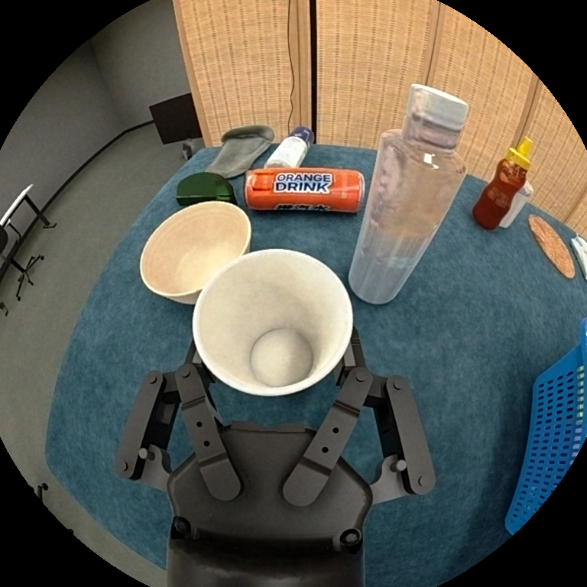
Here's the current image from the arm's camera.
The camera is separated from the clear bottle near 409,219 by 0.118 meters.
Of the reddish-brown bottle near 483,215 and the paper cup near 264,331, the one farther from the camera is the reddish-brown bottle.
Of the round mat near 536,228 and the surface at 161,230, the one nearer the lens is the surface at 161,230.
